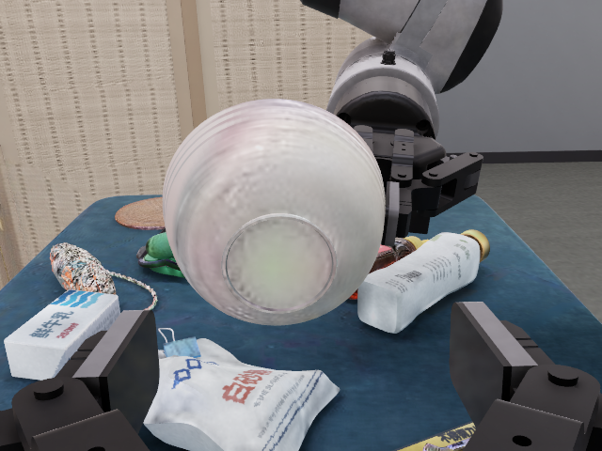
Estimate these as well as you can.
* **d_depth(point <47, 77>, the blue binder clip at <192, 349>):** 77.8 centimeters
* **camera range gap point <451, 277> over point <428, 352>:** 8.9 centimeters
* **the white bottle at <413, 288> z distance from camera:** 61.5 centimeters
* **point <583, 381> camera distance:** 10.3 centimeters
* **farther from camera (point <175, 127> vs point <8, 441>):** point <175, 127>
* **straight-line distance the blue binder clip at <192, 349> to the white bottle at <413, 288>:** 23.5 centimeters
